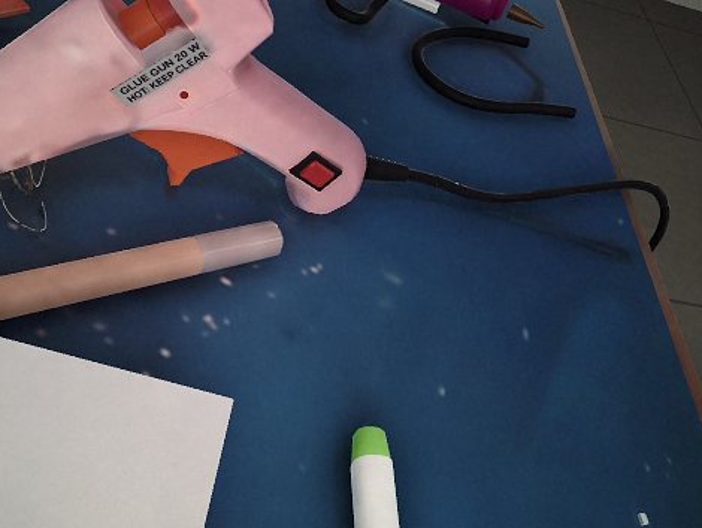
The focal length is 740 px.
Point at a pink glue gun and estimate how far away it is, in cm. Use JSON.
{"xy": [169, 91], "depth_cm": 20.4}
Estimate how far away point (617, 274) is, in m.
0.31
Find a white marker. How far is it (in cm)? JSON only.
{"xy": [372, 483], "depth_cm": 20.1}
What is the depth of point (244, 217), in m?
0.27
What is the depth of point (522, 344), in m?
0.27
